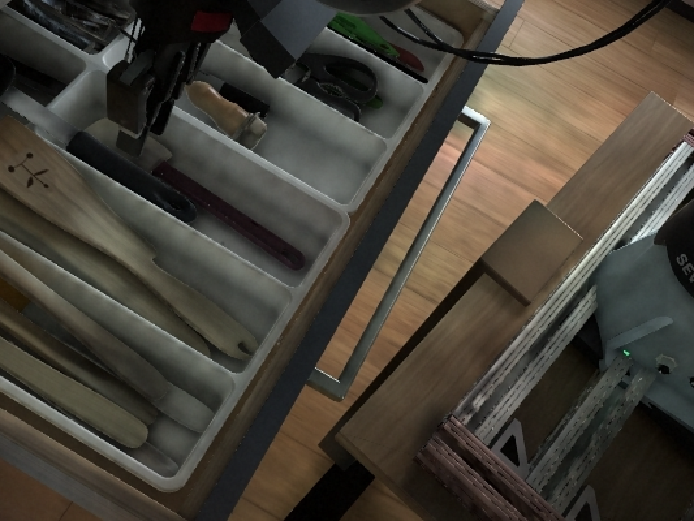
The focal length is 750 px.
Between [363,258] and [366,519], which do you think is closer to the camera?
[363,258]

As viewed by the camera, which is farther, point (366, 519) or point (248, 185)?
point (366, 519)

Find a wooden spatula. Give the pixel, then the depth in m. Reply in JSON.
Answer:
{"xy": [24, 168], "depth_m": 0.614}

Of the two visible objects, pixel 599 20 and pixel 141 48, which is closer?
pixel 141 48

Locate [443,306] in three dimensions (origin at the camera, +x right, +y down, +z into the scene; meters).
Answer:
(0.104, 0.050, 0.811)

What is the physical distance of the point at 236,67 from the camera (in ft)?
2.457

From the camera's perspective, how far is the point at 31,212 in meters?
0.610

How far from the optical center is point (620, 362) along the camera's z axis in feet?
2.199

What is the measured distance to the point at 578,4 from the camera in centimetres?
219.9

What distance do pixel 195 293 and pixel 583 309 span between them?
348mm

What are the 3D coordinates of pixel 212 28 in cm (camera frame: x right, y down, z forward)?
(-9.4, -16.3, 52.7)

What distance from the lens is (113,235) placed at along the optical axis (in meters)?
0.626

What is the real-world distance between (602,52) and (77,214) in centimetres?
185.6

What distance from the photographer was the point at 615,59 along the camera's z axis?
2125mm

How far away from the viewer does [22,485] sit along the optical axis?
123.4cm

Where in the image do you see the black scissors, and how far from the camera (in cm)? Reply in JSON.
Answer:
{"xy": [317, 60], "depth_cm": 78.8}

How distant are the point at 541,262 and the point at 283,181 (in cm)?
26.5

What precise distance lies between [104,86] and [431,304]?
1017 millimetres

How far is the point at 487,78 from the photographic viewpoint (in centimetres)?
195.8
